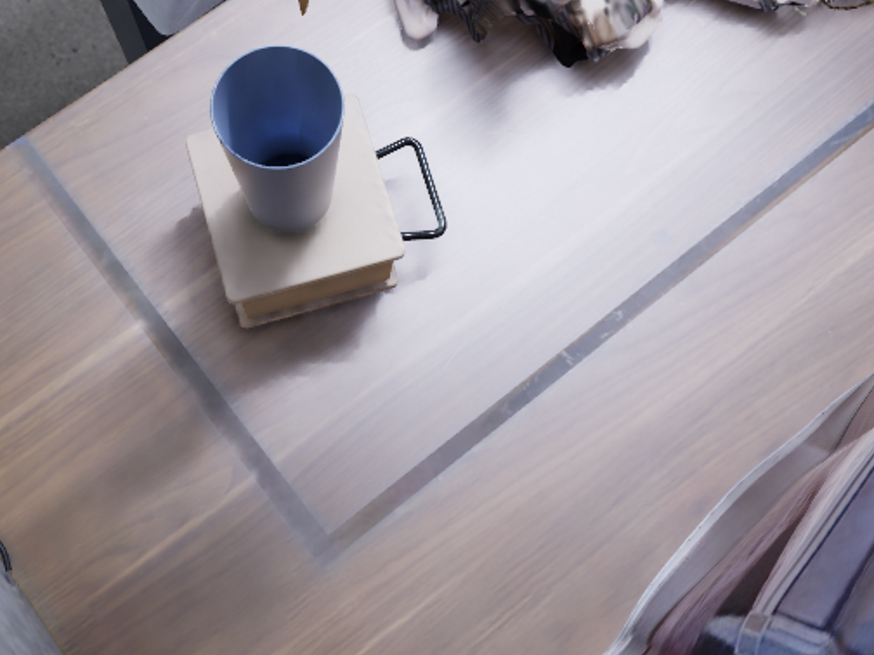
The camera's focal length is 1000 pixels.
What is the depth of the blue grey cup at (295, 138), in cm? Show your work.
Physical size ~ 8.1 cm
Edge pixels: (217, 138), (341, 138)
Apparent size = 341 - 217 = 124 px
Depth = focal length * physical size / apparent size = 1000 * 8.1 / 124 = 65.3 cm
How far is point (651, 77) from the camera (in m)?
0.967
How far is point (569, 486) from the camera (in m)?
0.877
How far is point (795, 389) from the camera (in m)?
0.898
